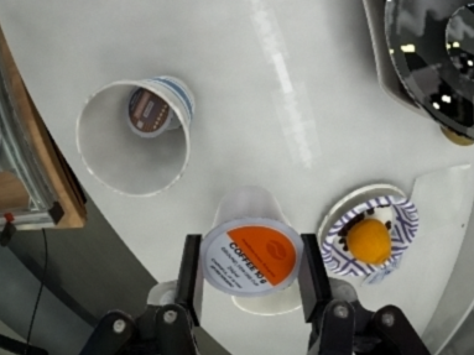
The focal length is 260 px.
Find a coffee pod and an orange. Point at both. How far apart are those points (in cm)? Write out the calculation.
Coffee pod: pixel (253, 239), depth ≈ 11.0 cm
Orange: pixel (366, 243), depth ≈ 29.9 cm
Difference in the image plane ≈ 16.8 cm
Depth difference = 29.9 - 11.0 = 18.9 cm
Distance = √(difference in the image plane² + depth difference²) = √(16.8² + 18.9²) = 25.3 cm
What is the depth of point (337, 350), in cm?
6.8
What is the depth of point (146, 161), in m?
0.220
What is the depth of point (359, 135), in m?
0.280
